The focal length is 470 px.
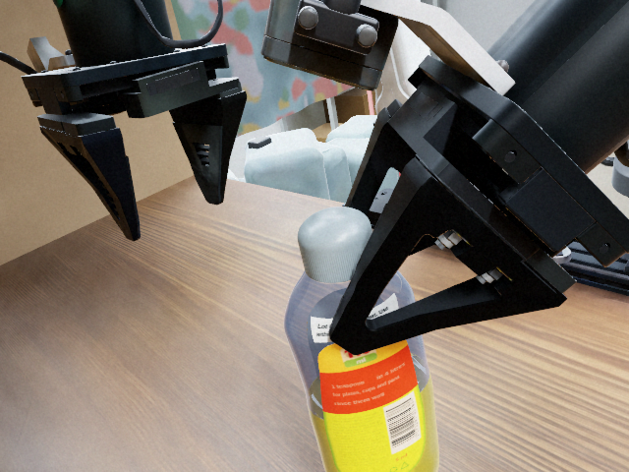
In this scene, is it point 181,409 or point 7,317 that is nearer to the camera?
point 181,409

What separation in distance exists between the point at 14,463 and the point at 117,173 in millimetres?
319

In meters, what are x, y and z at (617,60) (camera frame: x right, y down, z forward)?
(0.089, -0.051, 0.139)

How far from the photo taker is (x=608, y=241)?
0.140 metres

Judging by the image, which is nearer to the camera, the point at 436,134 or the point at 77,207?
the point at 436,134

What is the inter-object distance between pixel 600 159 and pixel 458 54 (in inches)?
2.45

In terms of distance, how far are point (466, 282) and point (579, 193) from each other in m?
0.057

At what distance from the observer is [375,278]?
16.6 cm

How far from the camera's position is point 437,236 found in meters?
0.149

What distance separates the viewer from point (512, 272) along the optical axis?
15.3 cm

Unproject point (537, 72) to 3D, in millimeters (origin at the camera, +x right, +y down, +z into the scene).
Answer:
(69, -51, 147)

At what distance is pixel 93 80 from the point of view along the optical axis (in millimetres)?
236

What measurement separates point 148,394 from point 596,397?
15.33 inches

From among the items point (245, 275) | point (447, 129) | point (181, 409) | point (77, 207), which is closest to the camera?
point (447, 129)

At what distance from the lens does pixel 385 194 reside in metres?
0.675

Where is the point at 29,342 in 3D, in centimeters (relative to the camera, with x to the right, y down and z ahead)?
(-34.4, 12.9, 57.1)

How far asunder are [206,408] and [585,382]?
0.321m

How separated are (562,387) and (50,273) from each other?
69.8cm

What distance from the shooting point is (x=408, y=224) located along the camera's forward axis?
0.484 feet

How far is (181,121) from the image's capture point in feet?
1.079

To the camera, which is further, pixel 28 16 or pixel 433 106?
pixel 28 16

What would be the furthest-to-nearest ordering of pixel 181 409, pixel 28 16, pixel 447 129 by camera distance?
pixel 28 16 > pixel 181 409 > pixel 447 129

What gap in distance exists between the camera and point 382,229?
0.159m
